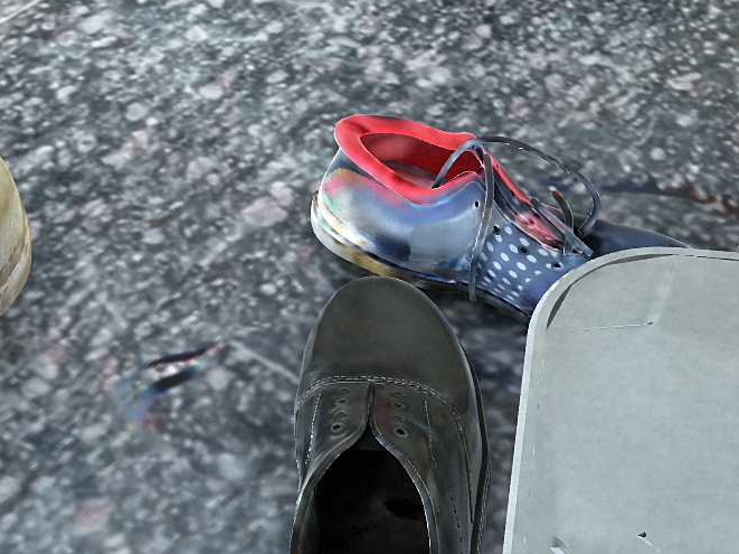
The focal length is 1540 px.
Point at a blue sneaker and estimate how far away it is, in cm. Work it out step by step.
Position in the image: (429, 206)
Edge pixels: (473, 300), (528, 144)
Size in pixels = √((528 - 473)² + (300 - 144)²) = 165 px
Real size ≈ 9.3 cm
Distance from the camera = focal length × real size / size in pixels = 1540 × 9.3 / 165 = 86.8 cm
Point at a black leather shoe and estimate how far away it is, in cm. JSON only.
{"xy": [362, 534], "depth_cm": 73.5}
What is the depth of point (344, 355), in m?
0.78
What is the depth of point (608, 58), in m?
1.05
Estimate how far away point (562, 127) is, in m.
0.99
